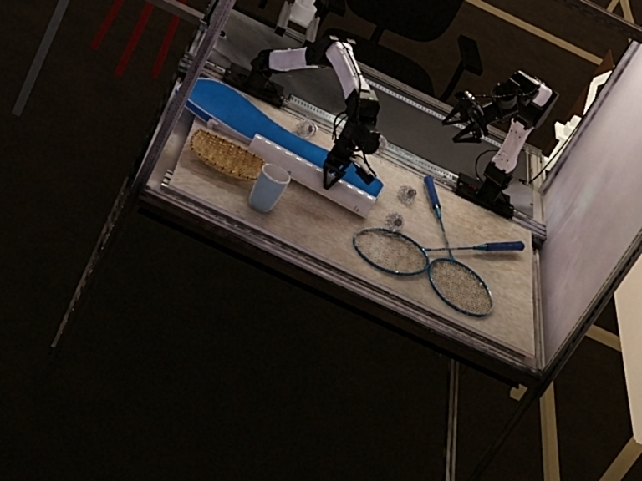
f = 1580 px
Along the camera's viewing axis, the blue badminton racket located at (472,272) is 4.52m out.
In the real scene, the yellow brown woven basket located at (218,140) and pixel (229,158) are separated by 0.06m, point to point.
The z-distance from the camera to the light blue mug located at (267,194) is 4.23m.
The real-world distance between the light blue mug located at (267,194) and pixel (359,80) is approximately 0.44m.
